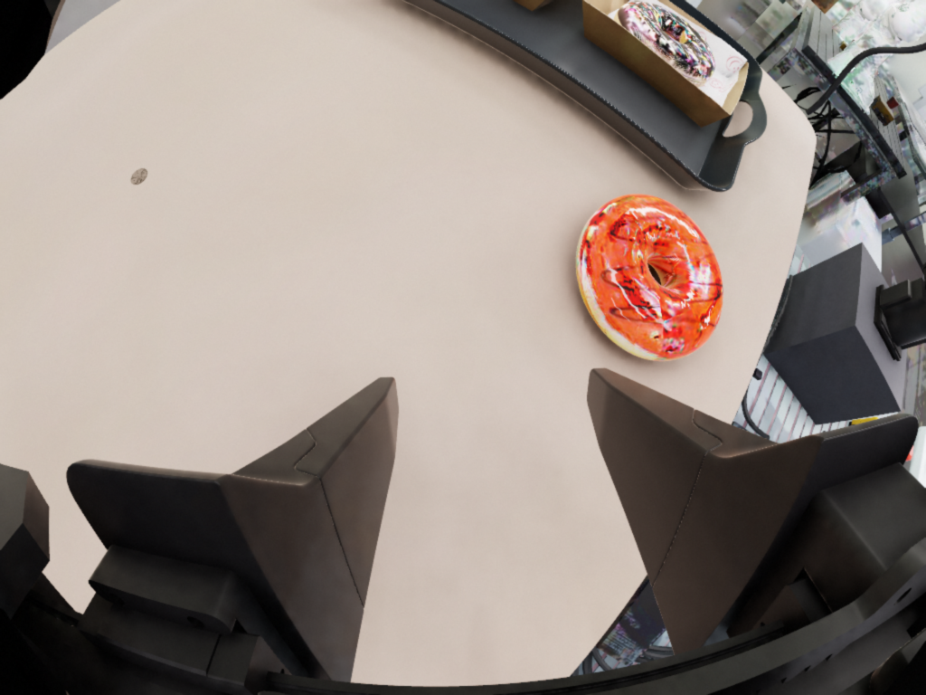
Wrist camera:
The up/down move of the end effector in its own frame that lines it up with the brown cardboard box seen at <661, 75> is 14.1 cm up.
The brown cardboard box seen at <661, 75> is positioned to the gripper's right.
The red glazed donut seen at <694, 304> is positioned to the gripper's right.
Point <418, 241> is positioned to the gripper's left.
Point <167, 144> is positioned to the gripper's left.
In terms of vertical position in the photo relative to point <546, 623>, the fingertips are further up.
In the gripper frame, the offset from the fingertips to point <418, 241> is 2.8 cm left, 2.0 cm up and 11.2 cm forward.
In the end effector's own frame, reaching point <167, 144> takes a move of 17.6 cm left, 8.7 cm up and 12.6 cm forward.
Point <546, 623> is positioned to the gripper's right.
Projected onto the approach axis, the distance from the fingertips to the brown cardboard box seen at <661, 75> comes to 22.2 cm.
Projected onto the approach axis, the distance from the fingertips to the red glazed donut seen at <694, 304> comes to 8.9 cm.
